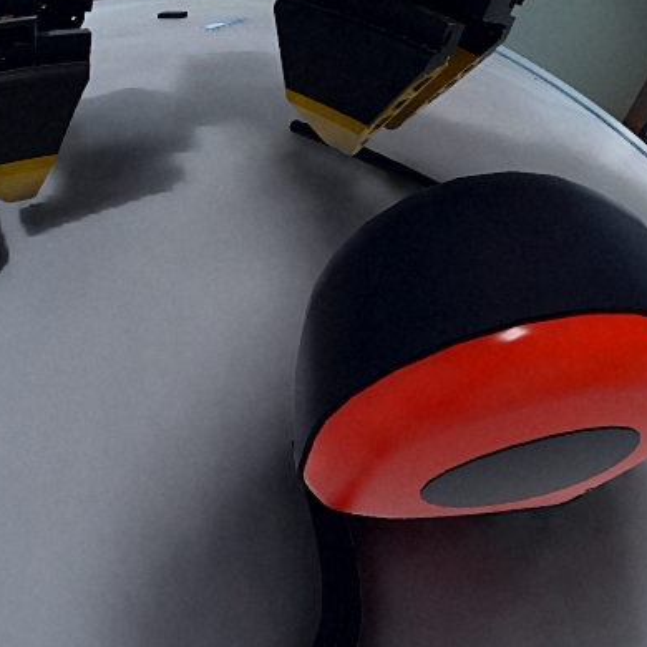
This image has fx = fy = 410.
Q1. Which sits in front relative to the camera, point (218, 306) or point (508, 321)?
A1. Point (508, 321) is the nearer one.

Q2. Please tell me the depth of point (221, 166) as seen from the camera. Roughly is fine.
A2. 18 cm.

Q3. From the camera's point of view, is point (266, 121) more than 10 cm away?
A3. Yes.

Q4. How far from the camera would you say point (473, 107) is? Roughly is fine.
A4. 31 cm, roughly.

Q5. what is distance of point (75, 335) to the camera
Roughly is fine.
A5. Point (75, 335) sits about 11 cm away.

